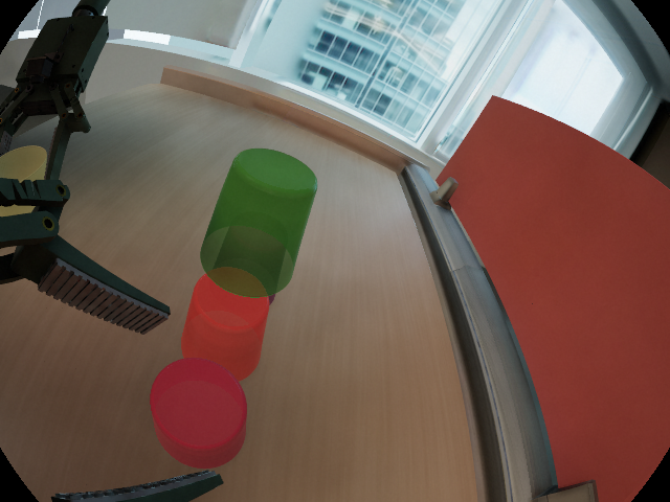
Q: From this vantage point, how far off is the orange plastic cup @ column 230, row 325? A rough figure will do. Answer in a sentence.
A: The camera is 16 centimeters from the orange plastic cup @ column 230, row 325.
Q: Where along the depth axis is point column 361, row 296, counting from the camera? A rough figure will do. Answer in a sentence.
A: Point column 361, row 296 sits about 36 centimeters away.
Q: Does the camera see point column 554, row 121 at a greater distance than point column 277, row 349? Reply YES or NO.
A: YES
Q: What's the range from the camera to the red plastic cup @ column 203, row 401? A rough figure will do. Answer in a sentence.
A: The red plastic cup @ column 203, row 401 sits about 12 centimeters away.
